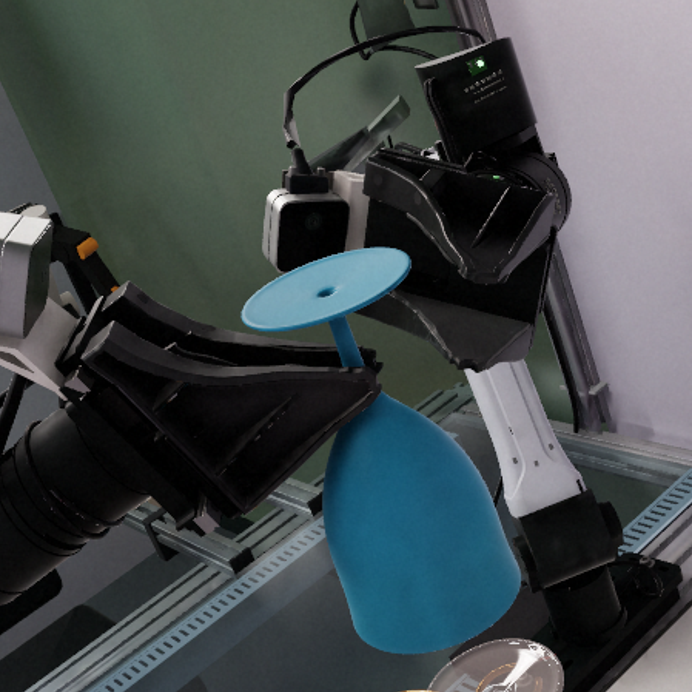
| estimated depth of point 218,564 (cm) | 145 |
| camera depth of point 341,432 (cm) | 54 |
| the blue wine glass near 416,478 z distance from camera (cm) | 52 |
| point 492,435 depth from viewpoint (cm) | 103 |
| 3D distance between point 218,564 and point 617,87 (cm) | 72 |
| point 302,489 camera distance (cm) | 151 |
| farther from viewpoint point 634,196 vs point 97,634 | point 97,634 |
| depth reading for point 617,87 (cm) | 118 |
